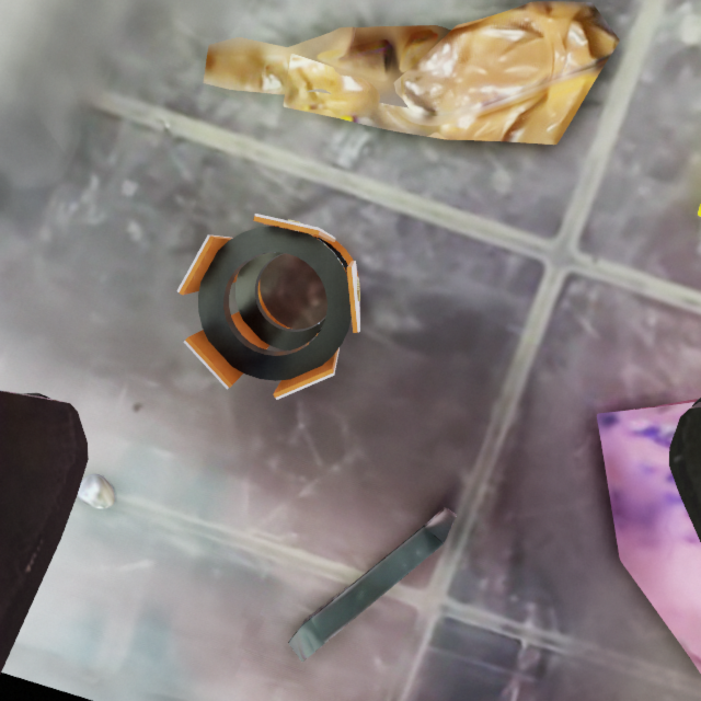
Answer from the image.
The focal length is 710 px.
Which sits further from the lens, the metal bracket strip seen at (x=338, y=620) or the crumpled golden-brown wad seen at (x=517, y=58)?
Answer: The metal bracket strip.
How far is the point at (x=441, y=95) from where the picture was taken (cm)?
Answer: 24.3 cm.
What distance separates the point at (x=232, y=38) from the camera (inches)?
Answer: 9.7 in.
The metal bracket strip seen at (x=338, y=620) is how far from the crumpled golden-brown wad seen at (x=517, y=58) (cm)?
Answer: 21.3 cm.
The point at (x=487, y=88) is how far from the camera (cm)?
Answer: 23.9 cm.
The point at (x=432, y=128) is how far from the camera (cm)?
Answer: 24.8 cm.
